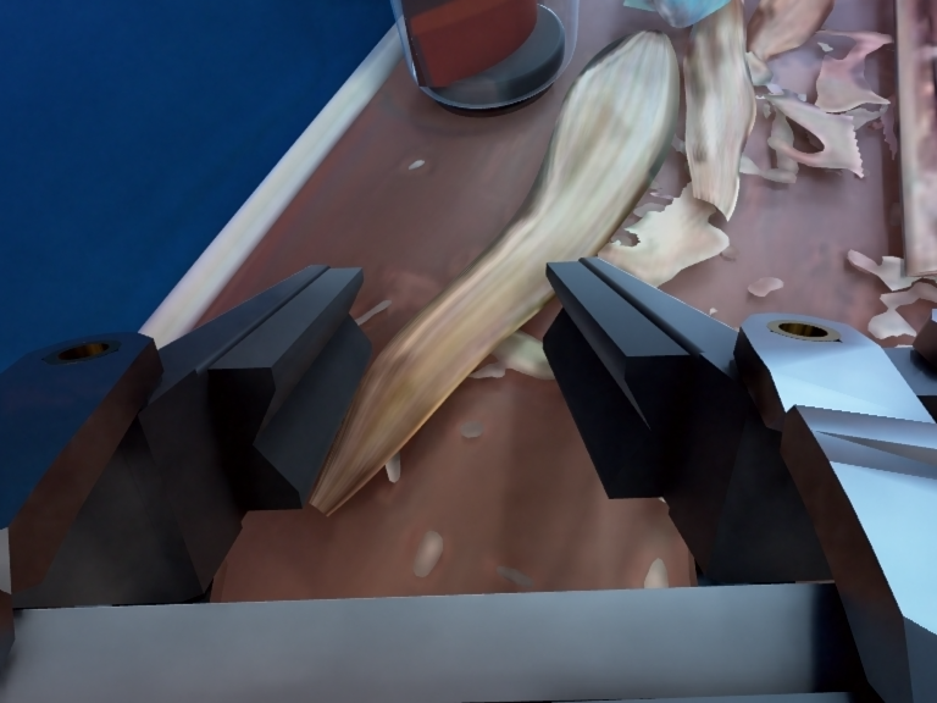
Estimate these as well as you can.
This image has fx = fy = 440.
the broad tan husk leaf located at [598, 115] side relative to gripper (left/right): Right
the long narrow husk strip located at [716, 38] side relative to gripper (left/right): Right
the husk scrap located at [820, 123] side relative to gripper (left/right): Right
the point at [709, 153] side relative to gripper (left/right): Right
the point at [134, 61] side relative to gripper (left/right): Left
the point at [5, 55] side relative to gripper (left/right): Left
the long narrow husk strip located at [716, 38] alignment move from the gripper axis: 3.5 inches right; 2.8 inches up
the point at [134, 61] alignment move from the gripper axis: 3.2 inches left; 2.2 inches up
